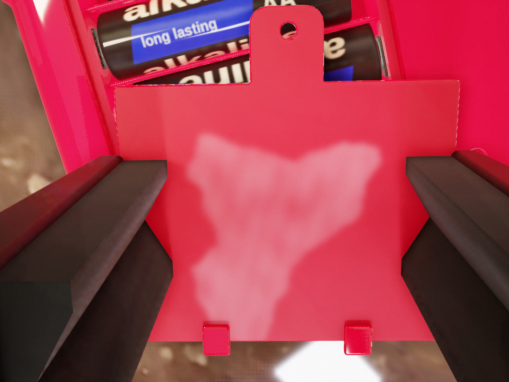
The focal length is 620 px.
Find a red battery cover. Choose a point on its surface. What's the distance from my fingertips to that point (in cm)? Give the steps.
Where the fingertips would meet: pixel (285, 216), depth ≈ 11.0 cm
Red battery cover: pixel (258, 233), depth ≈ 11.0 cm
Ahead = object depth - fingertip depth = 11.0 - 11.0 = 0.0 cm
Right of the fingertips ≈ -0.5 cm
Down from the fingertips ≈ 0.3 cm
Total distance = √(ahead² + right² + down²) = √(0.0² + (-0.5)² + 0.3²) = 0.6 cm
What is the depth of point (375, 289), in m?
0.112
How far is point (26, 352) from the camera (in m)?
0.058
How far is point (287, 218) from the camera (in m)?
0.109
